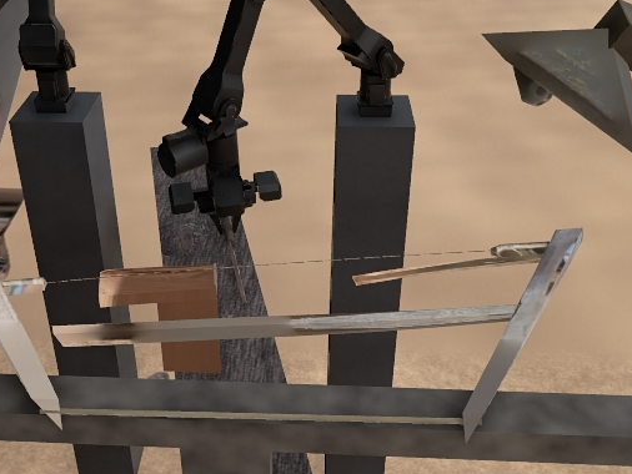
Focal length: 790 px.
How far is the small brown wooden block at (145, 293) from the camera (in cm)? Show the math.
True span: about 15.2 cm
Edges: (98, 296), (217, 290)
Span in pixels = sqrt((217 - 98)^2 + (296 - 290)^2) = 119 px
Depth = focal length * true span / span in pixels = 790 * 15.2 / 119 = 100.9 cm
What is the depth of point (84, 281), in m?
1.648
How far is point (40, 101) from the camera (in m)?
1.485
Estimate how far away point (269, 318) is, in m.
0.946
